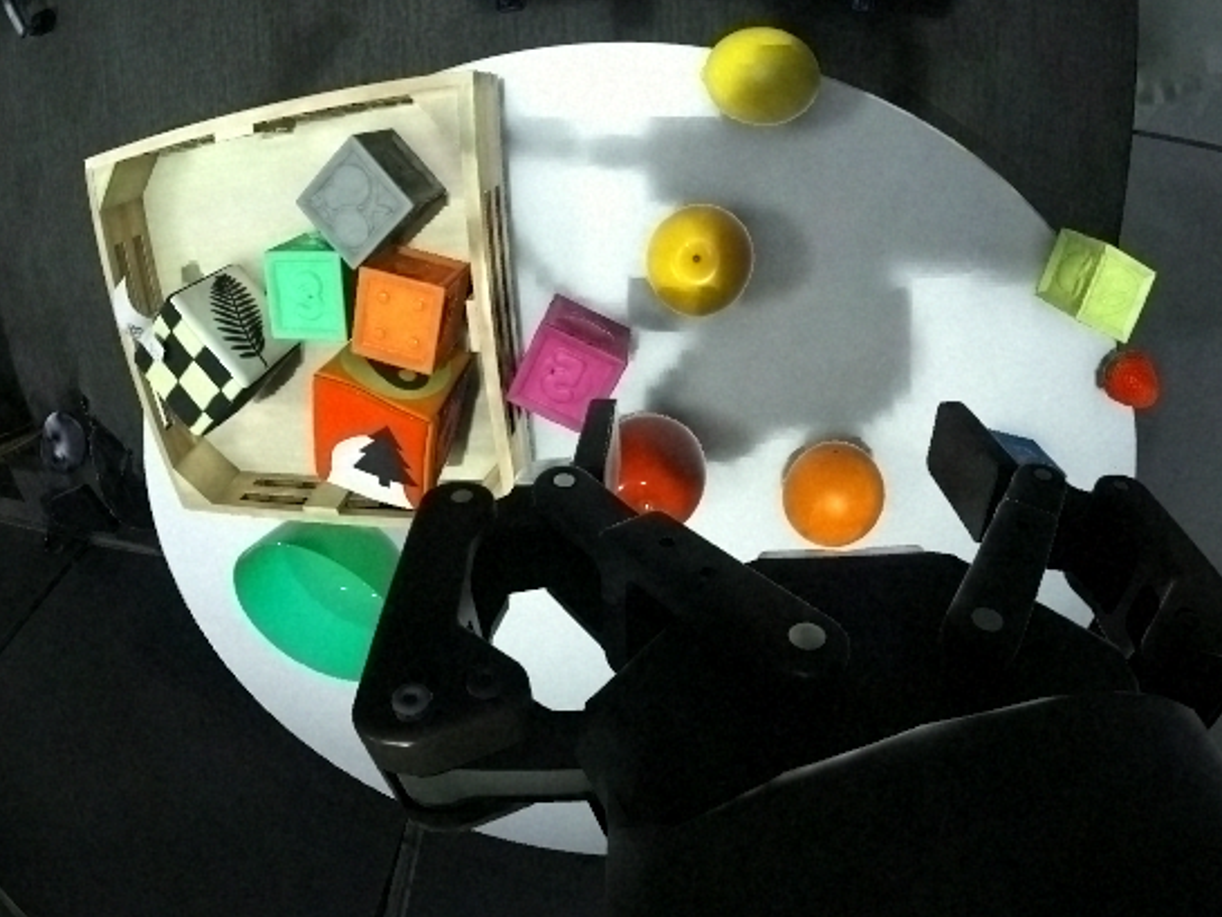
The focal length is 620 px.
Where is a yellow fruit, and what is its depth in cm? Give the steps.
Position in the image: (689, 261)
Opposite edges: (699, 204), (699, 315)
Apparent span = 315 - 204 = 111 px
Actual span ~ 6.0 cm
Depth = focal length * actual span / apparent span = 620 * 6.0 / 111 = 33.5 cm
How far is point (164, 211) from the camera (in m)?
0.332
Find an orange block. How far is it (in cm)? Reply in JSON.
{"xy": [422, 321], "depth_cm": 32.7}
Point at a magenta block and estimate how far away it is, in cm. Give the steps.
Position in the image: (563, 382)
Opposite edges: (529, 345), (616, 387)
Apparent span = sqrt((616 - 529)**2 + (387 - 345)**2) = 97 px
Actual span ~ 5.4 cm
Depth = focal length * actual span / apparent span = 620 * 5.4 / 97 = 34.5 cm
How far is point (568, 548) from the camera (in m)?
0.113
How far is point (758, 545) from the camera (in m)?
0.471
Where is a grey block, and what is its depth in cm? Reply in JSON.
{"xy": [355, 189], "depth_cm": 29.0}
